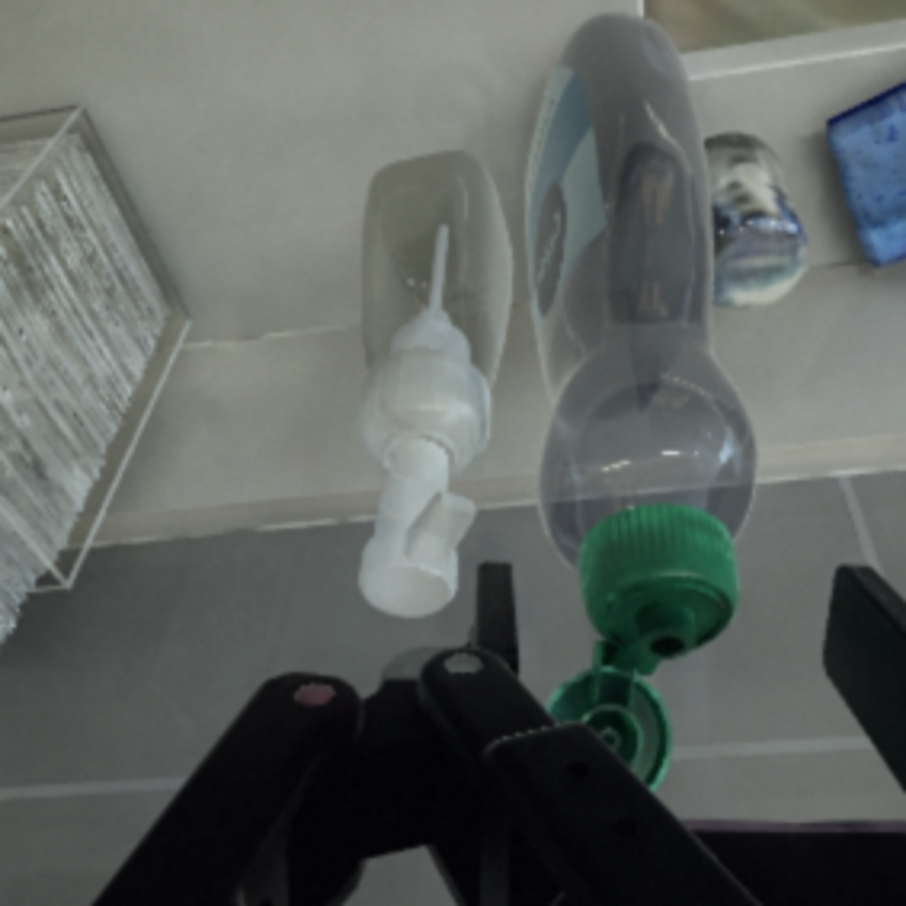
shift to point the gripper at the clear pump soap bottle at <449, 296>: left by 0.046 meters and up by 0.040 meters
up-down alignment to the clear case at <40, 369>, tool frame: up by 0.016 meters
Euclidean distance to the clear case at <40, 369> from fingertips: 0.228 meters
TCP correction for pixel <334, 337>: left by 0.102 meters and up by 0.009 meters
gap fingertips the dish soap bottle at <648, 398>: 0.042 meters
